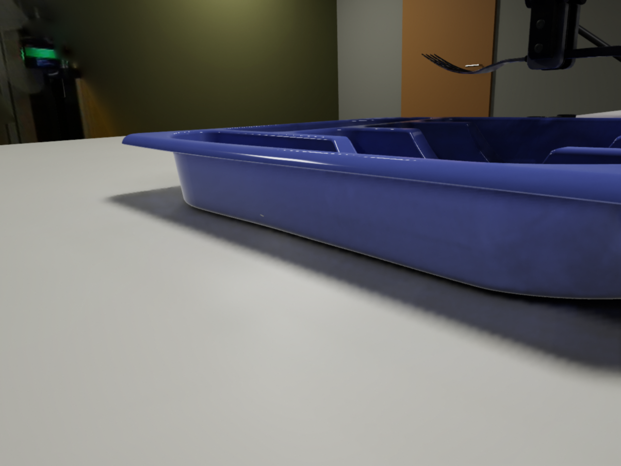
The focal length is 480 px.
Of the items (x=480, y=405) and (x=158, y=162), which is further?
(x=158, y=162)

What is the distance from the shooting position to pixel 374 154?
1.113ft

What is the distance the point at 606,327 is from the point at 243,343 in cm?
10.3

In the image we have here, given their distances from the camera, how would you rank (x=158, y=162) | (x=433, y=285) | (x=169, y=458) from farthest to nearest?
(x=158, y=162)
(x=433, y=285)
(x=169, y=458)

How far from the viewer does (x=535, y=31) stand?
0.999 ft

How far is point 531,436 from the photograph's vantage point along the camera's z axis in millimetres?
96

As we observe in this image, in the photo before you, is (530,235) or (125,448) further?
(530,235)

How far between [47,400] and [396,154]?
26.0 cm

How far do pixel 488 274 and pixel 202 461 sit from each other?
109mm

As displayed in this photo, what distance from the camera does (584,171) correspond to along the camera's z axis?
0.401ft

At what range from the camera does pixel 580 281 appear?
15.1 cm

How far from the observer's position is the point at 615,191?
11.3 centimetres

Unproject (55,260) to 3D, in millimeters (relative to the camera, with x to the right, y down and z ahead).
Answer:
(-115, 12, 218)

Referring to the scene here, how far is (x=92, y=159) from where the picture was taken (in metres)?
0.632

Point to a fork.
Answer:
[489, 69]

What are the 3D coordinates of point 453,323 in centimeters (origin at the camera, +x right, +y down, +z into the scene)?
(4.3, 2.7, 14.4)

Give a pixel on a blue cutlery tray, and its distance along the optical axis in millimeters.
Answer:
(486, 188), 137 millimeters

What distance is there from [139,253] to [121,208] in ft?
0.370

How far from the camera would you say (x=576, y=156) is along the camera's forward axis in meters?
0.179
